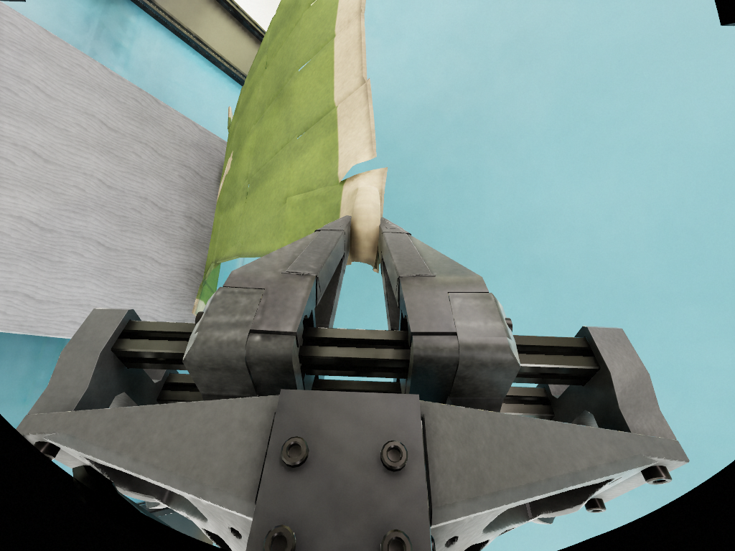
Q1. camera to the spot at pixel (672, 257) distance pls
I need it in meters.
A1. 0.344 meters.

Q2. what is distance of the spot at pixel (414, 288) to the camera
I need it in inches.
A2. 3.8 inches.

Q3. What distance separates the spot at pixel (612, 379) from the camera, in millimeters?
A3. 88 millimeters.

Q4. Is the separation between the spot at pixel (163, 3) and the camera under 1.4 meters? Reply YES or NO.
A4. YES.

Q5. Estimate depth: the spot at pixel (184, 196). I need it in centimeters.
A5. 53.7 centimeters.

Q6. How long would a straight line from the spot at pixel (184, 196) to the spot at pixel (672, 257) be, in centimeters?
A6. 62.1 centimeters.

